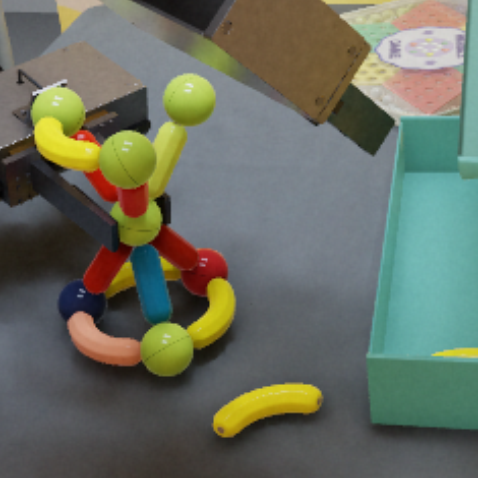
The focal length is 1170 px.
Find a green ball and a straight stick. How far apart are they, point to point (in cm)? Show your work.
Green ball: pixel (163, 346), depth ≈ 74.5 cm
Straight stick: pixel (155, 281), depth ≈ 76.0 cm
Offset in the image plane ≈ 4.0 cm
Depth offset = 76.0 - 74.5 = 1.5 cm
Total distance = √(offset in the image plane² + depth offset²) = √(4.0² + 1.5²) = 4.3 cm
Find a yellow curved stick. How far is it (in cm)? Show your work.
Location: (228, 424)
Edge pixels: (213, 422), (318, 390)
Span in the image = √((318 - 213)² + (422 - 390)²) = 110 px
Real span ≈ 6.6 cm
Distance = focal length · real span / span in the image = 1170 · 6.6 / 110 = 70.2 cm
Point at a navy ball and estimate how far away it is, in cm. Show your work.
Location: (92, 304)
Edge pixels: (57, 299), (107, 303)
Span in the image = √((107 - 57)² + (303 - 299)²) = 50 px
Real span ≈ 3.4 cm
Distance = focal length · real span / span in the image = 1170 · 3.4 / 50 = 79.6 cm
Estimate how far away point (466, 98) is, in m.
0.674
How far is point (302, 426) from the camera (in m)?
0.713
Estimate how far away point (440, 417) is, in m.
0.696
